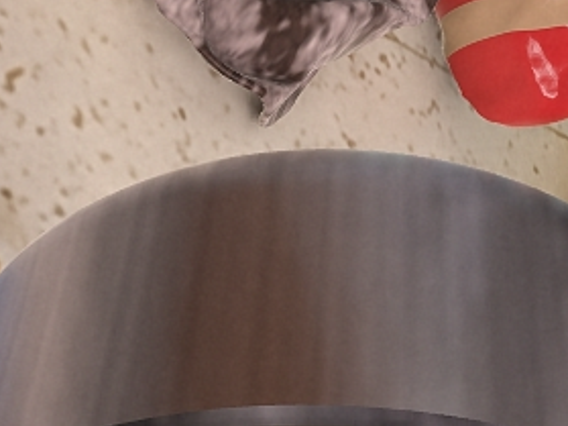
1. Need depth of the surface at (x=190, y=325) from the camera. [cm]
7.3 cm
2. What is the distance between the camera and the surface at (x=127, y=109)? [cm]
41.2 cm
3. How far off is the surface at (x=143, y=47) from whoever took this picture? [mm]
421 mm
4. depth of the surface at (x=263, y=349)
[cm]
7.1 cm
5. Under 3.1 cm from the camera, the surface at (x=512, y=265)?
no
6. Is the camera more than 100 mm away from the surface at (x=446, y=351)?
no
